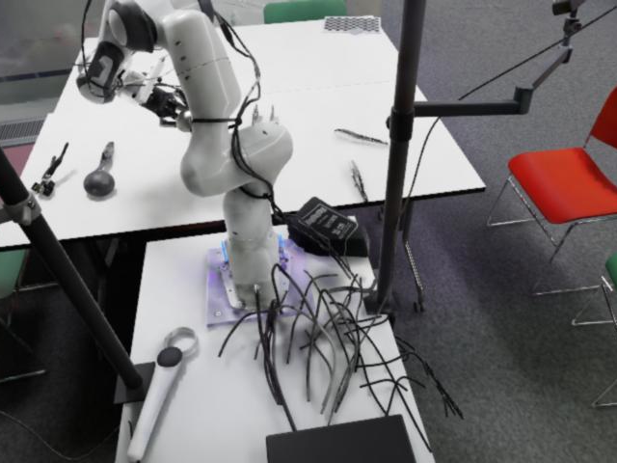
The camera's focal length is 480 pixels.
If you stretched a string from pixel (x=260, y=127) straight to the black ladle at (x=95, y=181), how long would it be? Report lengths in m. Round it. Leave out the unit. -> 0.7
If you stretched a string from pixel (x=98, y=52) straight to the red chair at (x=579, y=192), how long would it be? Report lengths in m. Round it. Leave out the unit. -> 1.8
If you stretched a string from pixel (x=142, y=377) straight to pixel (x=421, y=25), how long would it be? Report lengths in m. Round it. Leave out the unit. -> 0.9
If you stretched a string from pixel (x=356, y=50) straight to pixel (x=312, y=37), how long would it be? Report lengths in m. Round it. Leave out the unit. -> 0.3
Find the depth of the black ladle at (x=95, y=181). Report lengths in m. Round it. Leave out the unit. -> 1.5
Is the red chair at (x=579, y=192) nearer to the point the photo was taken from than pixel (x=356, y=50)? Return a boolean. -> True
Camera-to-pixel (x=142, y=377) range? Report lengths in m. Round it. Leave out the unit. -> 1.0
